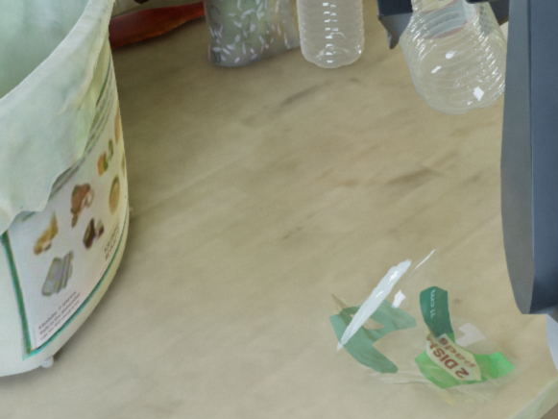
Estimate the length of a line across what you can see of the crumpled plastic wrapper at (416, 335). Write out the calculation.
Actual size ≈ 9.5 cm
Edges: (375, 288), (476, 403)
Size in the image = √((476 - 375)² + (403 - 288)²) = 153 px
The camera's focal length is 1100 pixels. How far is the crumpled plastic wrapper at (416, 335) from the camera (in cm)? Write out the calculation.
Distance from the camera = focal length × actual size / size in the image = 1100 × 9.5 / 153 = 68.3 cm
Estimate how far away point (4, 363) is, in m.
0.701
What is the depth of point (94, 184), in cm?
71.9
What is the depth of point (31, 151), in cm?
62.6
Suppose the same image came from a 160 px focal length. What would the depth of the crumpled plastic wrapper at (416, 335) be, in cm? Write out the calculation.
Distance from the camera = focal length × actual size / size in the image = 160 × 9.5 / 153 = 9.9 cm
